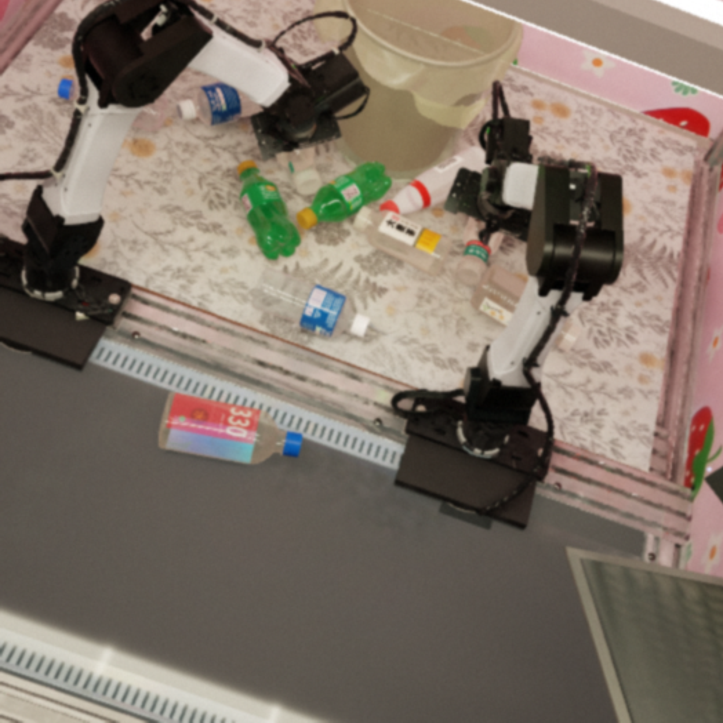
Measured side to side, is the plastic bottle at (195, 431) larger than 0.2 m?
no
In the real world, how wide is the green plastic bottle at (273, 221)? Use metres.
0.06
How long is the plastic bottle at (195, 431) from one end to the other? Use metres.
0.15
For this image, determine the depth of the green plastic bottle at (273, 221). Use metres.
1.46
